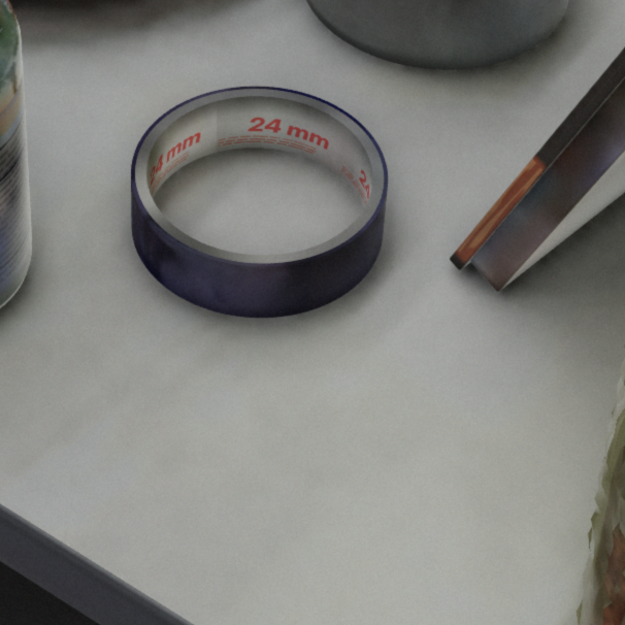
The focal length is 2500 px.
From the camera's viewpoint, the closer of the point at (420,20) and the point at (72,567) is the point at (72,567).
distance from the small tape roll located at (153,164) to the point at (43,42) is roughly 9.1 cm
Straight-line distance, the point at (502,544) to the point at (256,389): 9.8 cm.
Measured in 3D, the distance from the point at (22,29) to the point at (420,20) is 14.8 cm.
